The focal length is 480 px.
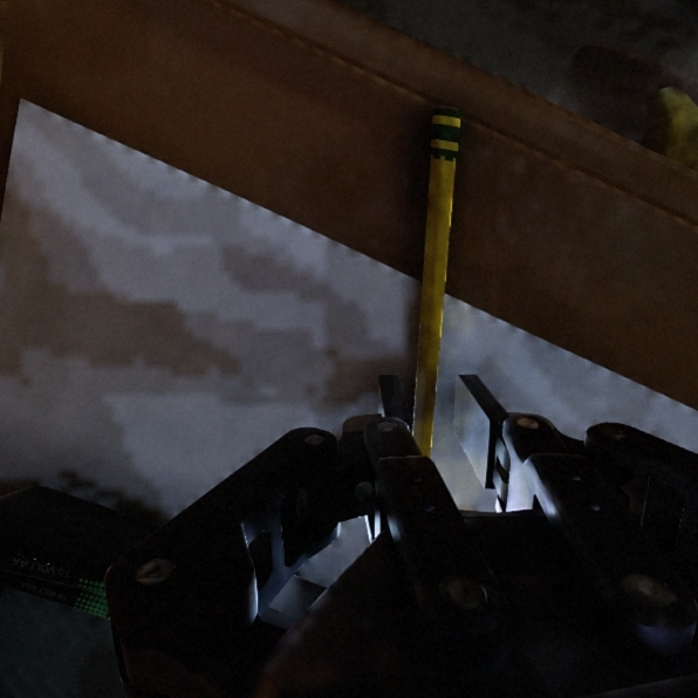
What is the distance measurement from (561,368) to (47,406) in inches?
7.65

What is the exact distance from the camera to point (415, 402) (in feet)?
0.58

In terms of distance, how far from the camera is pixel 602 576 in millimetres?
68

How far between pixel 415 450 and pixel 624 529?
0.04 m

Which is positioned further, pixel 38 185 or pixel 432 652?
pixel 38 185

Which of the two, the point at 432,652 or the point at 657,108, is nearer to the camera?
the point at 432,652

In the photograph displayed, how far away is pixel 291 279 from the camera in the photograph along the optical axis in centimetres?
16.2

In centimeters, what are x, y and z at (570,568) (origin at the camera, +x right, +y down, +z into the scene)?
(3.6, 3.5, 7.8)

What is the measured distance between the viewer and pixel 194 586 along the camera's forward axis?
72mm

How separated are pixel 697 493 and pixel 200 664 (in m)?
0.10

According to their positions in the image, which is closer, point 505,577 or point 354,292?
point 505,577

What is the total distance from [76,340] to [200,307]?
0.05 m

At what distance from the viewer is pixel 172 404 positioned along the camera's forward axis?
0.18 meters

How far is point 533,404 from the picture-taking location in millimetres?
178

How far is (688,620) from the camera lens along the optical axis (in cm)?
6.1

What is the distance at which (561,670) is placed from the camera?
6.1cm

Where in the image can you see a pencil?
(429, 357)

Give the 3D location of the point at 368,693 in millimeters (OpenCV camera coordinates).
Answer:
(2, 42, 59)
